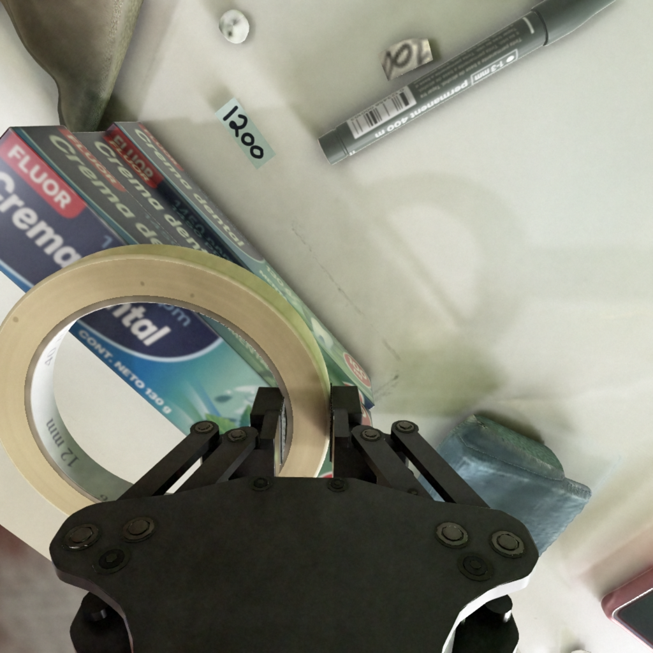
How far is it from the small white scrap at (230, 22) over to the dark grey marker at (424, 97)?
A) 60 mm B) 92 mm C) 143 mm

B

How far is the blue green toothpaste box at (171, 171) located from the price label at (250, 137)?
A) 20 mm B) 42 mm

B

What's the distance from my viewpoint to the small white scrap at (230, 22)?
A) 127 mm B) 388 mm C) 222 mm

C

